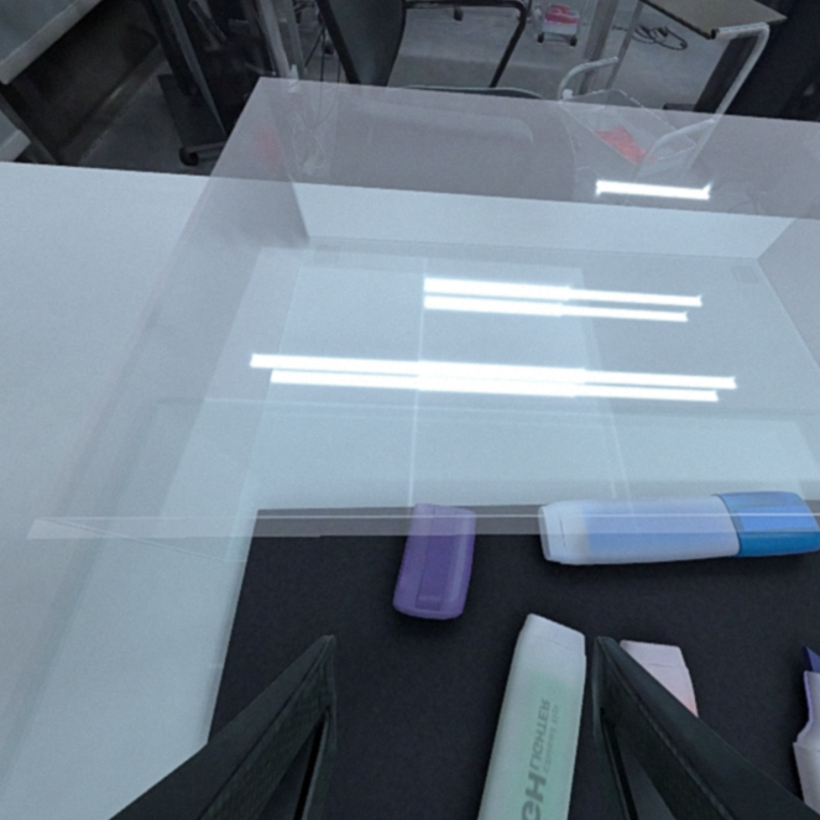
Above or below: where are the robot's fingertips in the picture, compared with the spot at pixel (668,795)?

Above

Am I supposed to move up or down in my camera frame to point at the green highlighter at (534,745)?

Down

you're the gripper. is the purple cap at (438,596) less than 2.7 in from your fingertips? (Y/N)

Y

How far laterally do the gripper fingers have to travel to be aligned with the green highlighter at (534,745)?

Right by 0.9 in

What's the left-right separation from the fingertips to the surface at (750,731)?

Right by 4.1 in

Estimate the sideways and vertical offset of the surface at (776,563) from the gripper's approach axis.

Right by 5.4 in, down by 1.2 in

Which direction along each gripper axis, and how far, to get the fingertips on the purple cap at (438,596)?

Left by 0.3 in, down by 0.9 in, forward by 1.8 in

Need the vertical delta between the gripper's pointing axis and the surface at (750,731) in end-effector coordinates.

Down by 2.8 in

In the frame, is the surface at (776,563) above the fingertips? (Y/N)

Y

